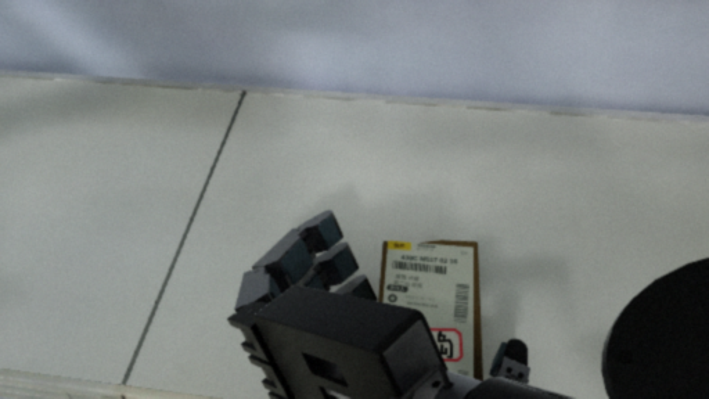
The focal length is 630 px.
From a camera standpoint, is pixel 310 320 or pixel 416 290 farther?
pixel 416 290

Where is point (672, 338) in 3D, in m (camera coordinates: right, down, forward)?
(0.080, 0.035, 0.158)

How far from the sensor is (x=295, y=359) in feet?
1.214

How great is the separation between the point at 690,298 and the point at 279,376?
28.4cm

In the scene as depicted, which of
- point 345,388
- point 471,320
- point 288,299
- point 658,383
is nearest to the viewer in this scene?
point 658,383

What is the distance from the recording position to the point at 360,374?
31.5 centimetres

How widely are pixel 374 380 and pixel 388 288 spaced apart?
0.689 ft

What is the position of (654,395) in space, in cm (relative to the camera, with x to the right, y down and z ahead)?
(7.0, 4.6, 14.8)

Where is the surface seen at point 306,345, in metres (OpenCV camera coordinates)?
(-0.026, 0.080, 0.347)

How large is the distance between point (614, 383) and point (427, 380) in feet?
0.471

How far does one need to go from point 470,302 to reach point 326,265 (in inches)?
4.76

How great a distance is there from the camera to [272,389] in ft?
1.372

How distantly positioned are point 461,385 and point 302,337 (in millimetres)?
95

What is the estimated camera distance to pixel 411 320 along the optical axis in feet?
1.003

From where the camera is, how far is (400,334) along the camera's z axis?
0.985ft

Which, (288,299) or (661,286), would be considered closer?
(661,286)

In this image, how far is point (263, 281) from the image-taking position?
441mm

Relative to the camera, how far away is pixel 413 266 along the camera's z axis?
1.733ft

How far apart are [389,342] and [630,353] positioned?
149 millimetres

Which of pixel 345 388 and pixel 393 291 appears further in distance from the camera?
pixel 393 291

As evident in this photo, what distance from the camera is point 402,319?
308 mm

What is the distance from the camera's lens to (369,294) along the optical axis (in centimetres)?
53.6

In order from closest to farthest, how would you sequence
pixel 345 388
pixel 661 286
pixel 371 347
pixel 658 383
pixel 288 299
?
pixel 658 383 < pixel 661 286 < pixel 371 347 < pixel 345 388 < pixel 288 299
